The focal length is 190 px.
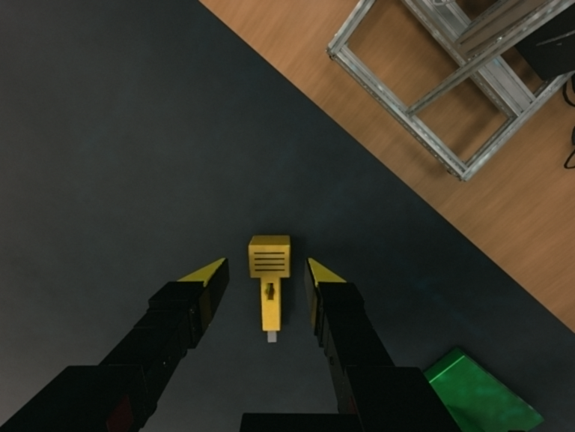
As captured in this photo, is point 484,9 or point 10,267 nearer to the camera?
point 10,267

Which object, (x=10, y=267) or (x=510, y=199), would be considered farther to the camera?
(x=510, y=199)

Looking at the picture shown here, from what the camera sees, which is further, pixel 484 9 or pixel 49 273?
pixel 484 9

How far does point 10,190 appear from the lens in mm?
147

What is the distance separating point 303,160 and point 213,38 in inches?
3.84

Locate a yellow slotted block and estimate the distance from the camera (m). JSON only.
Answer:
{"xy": [266, 252], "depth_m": 0.137}

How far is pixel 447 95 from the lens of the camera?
81.5 centimetres

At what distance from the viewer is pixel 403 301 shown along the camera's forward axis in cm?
17.5

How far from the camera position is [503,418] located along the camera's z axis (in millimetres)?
195

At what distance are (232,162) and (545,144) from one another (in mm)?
1441

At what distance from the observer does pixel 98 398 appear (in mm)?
49

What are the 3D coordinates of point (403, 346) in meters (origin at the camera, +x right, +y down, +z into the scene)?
(0.114, 0.127, 0.187)

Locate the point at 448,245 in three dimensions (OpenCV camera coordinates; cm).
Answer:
(13.7, 2.5, 16.1)

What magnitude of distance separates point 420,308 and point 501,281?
73 millimetres

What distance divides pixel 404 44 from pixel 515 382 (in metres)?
1.060

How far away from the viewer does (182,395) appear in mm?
200

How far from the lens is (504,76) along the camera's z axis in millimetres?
694

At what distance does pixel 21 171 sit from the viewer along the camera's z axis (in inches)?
5.66
